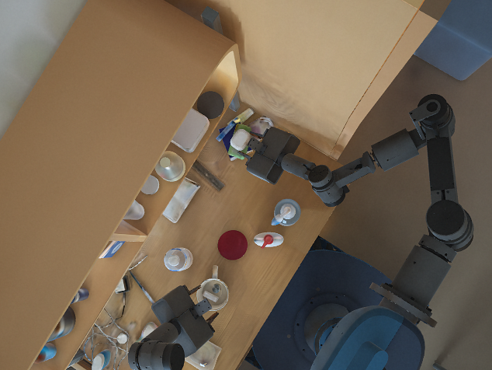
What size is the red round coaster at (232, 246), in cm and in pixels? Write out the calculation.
Physical size ≈ 8.5 cm
Opposite edges: (232, 230), (232, 260)
Apparent size = 260 - 230 = 30 px
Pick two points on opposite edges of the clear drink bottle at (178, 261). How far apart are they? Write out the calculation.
Physical size ≈ 6.0 cm
Opposite edges: (178, 248), (178, 271)
Apparent size = 271 - 248 = 23 px
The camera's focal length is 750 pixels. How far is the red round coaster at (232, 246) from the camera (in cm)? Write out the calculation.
Depth = focal length * physical size / apparent size = 750 * 8.5 / 30 = 212.5 cm
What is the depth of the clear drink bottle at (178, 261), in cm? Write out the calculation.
Depth = focal length * physical size / apparent size = 750 * 6.0 / 23 = 195.7 cm
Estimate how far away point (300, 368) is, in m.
2.532
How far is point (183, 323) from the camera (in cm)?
164.0
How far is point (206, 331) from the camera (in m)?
1.684
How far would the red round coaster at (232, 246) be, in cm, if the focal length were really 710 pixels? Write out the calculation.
Depth = focal length * physical size / apparent size = 710 * 8.5 / 30 = 201.2 cm
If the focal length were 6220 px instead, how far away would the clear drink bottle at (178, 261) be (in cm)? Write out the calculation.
Depth = focal length * physical size / apparent size = 6220 * 6.0 / 23 = 1622.6 cm
